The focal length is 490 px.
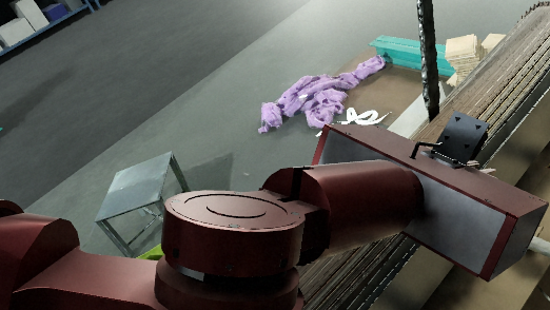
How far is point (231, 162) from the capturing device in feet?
6.49

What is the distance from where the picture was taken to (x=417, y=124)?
69.6 centimetres

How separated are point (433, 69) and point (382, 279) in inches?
9.41

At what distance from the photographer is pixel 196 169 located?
6.715ft

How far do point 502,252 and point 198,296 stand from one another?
6.97 inches

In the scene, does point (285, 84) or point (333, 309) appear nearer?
point (333, 309)

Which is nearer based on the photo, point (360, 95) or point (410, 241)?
point (410, 241)

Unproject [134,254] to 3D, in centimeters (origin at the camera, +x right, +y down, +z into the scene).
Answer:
(-49.5, 35.1, 174.0)

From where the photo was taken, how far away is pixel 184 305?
7.09 inches

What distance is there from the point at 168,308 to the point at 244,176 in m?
1.68

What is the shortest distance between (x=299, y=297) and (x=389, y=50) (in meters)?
2.05

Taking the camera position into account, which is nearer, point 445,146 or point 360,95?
point 445,146

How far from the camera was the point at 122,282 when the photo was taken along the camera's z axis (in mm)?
204

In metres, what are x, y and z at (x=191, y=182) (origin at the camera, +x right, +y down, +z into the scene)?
(-0.335, 0.112, 1.976)

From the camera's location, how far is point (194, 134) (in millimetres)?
2312

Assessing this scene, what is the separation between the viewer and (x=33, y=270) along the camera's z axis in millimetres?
198

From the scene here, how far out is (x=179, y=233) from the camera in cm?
18.1
